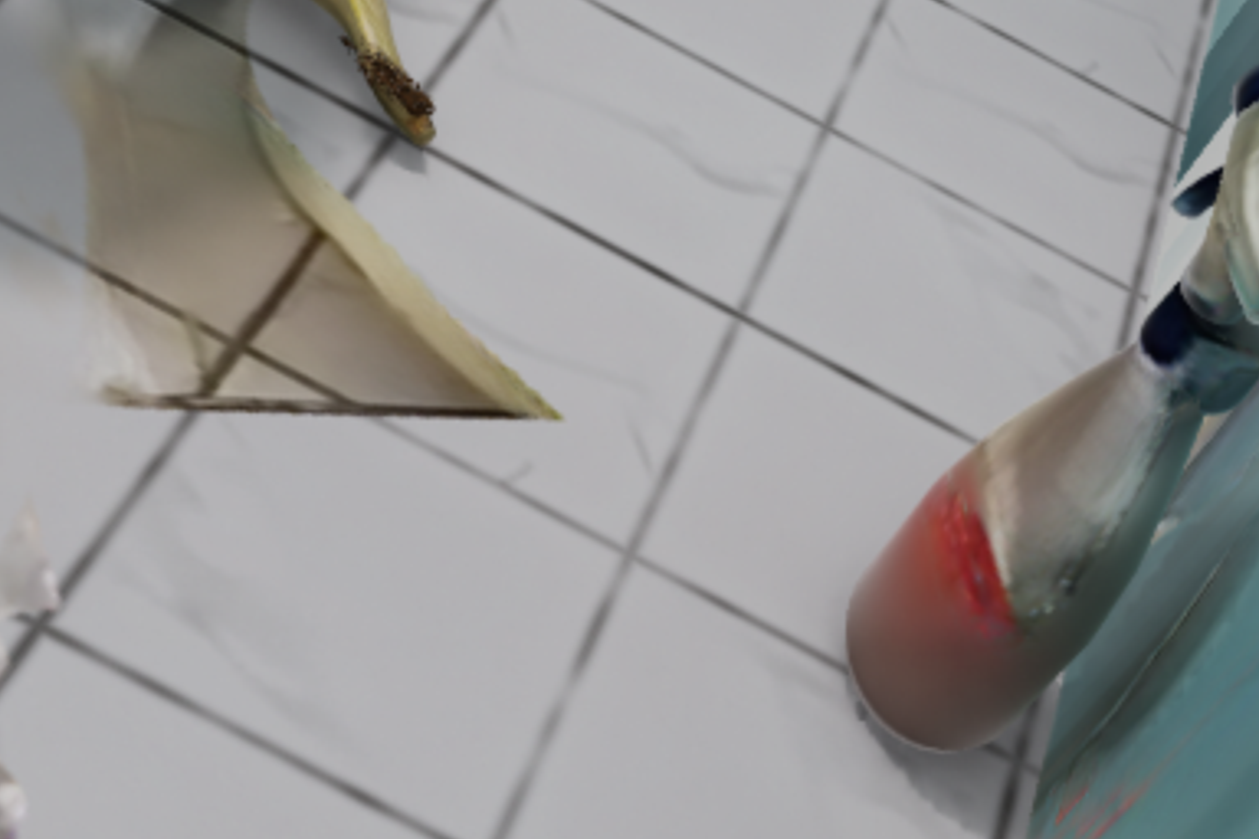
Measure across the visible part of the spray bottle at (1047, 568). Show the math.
Actual size ≈ 7.0 cm
Endpoints: (944, 474), (1104, 621)
Apparent size = √((1104 − 944)² + (621 − 474)²) = 217 px
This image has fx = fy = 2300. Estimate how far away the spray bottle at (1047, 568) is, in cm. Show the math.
Distance from the camera = focal length × actual size / apparent size = 2300 × 7.0 / 217 = 74.2 cm
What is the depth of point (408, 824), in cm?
67.9
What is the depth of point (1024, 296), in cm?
96.1
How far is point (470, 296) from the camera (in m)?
0.839
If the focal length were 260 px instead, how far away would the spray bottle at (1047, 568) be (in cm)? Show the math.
Distance from the camera = focal length × actual size / apparent size = 260 × 7.0 / 217 = 8.4 cm
